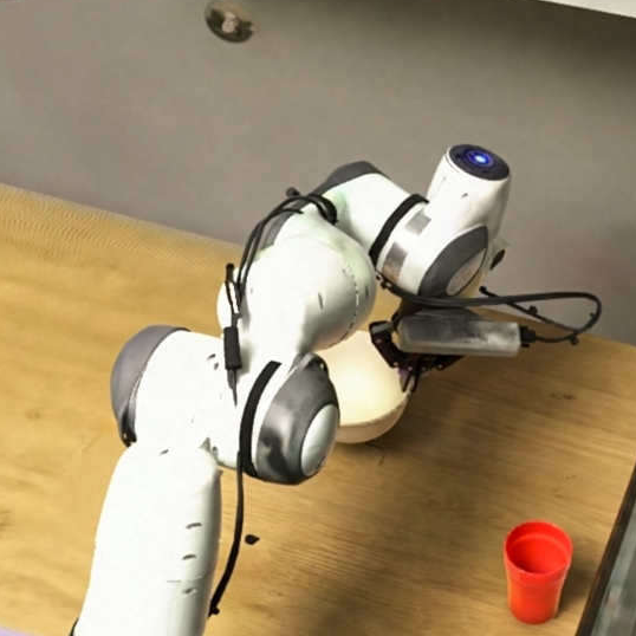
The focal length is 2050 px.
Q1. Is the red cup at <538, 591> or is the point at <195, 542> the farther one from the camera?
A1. red cup at <538, 591>

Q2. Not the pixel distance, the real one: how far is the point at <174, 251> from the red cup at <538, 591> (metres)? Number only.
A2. 0.75

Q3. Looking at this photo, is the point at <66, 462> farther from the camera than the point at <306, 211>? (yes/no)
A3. Yes

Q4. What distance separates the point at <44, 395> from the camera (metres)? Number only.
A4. 2.53

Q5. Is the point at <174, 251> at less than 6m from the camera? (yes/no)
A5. Yes

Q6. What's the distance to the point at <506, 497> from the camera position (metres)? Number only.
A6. 2.40

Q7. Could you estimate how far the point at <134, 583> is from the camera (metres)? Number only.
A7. 1.79

